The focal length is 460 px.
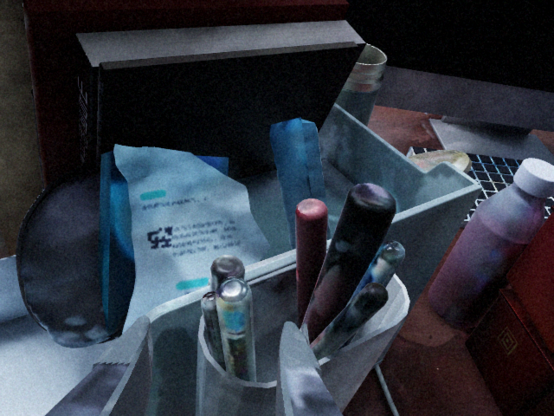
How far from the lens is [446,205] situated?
0.247 metres

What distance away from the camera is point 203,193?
194 mm

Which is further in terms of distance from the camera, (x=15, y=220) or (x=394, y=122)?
(x=394, y=122)

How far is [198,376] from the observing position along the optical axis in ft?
0.570

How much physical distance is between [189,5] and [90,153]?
9.0cm

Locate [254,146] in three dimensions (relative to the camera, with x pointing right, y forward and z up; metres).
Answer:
(-0.015, 0.301, 0.040)

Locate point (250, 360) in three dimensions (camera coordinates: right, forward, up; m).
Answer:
(-0.008, 0.145, -0.048)

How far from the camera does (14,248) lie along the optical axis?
358mm

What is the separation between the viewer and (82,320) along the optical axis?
21.1 cm

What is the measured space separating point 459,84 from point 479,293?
288 mm

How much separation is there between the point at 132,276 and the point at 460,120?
25.94 inches

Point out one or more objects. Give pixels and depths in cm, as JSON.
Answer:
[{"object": "silver pen", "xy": [239, 310], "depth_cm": 12.1}, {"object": "black pouch", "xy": [62, 279], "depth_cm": 21.7}, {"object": "black pen", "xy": [377, 295], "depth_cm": 13.6}]

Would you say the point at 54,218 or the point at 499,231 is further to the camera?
the point at 499,231

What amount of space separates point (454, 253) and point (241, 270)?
1.024 feet

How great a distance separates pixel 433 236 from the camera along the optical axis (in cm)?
26.5

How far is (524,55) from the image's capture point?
54.5 centimetres

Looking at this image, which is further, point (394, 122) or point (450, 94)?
point (394, 122)

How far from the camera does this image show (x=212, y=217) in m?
0.199
